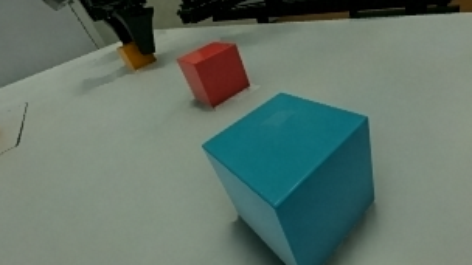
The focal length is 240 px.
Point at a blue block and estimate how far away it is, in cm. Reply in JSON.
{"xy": [292, 180], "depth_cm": 6.0}
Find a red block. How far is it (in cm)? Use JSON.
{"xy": [218, 82], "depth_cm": 19.6}
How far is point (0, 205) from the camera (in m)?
0.166
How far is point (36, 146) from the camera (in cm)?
24.1
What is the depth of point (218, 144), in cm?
8.2
